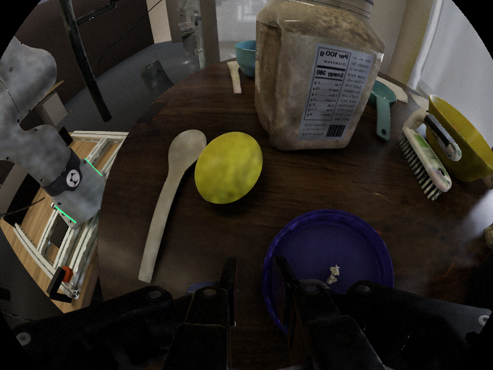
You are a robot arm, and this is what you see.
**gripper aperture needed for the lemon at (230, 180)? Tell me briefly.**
From the image, the width of the lemon at (230, 180) is estimated at 2.1 in.

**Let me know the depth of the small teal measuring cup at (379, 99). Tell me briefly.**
The distance from the camera to the small teal measuring cup at (379, 99) is 8.6 in.

